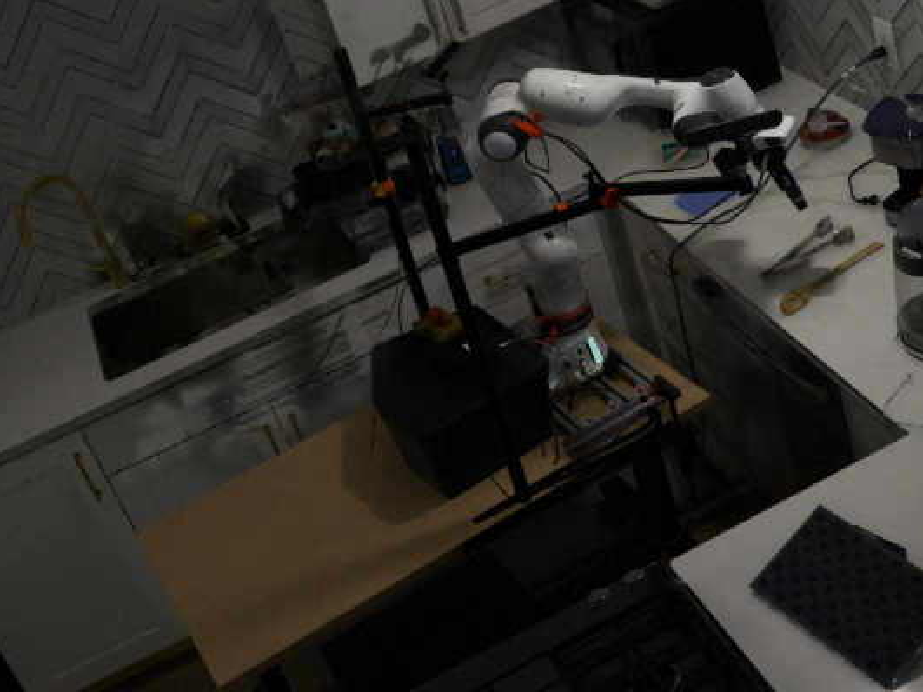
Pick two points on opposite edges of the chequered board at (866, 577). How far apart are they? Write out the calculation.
Actual size: about 20.2 cm
Opposite edges: (820, 640), (893, 542)
Apparent size = sqrt((893 - 820)^2 + (640 - 542)^2) = 122 px
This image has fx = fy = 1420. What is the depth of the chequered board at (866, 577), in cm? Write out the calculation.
Depth = focal length * actual size / apparent size = 1420 * 20.2 / 122 = 235.1 cm
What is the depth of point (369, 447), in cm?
334.6
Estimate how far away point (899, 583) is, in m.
2.244
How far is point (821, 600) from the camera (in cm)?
229.9
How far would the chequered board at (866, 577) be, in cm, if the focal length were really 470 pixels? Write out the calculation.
Depth = focal length * actual size / apparent size = 470 * 20.2 / 122 = 77.8 cm
